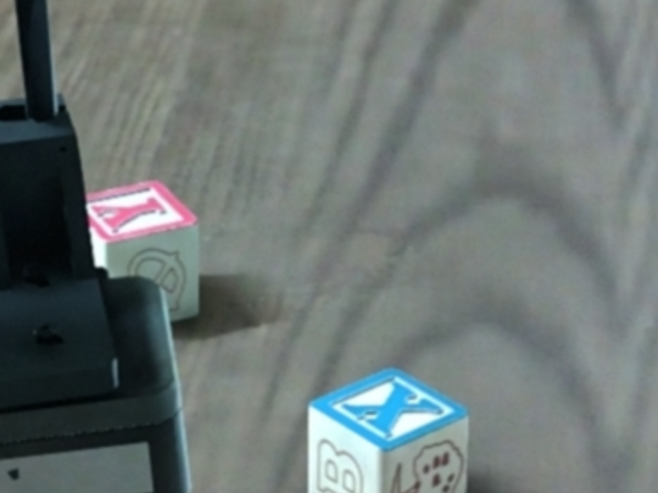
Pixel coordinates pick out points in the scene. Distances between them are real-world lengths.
### Let me check the distance from the spot at pixel (450,414) to the spot at pixel (231,270).
15 cm

### Let me check the distance from the spot at pixel (599,88) to the spot at pixel (128,414).
54 cm

### Let me check the distance from the spot at pixel (229,102) to the spot at pixel (122,334).
49 cm

### What's the range from the camera to the spot at pixel (128,414)?
52 cm

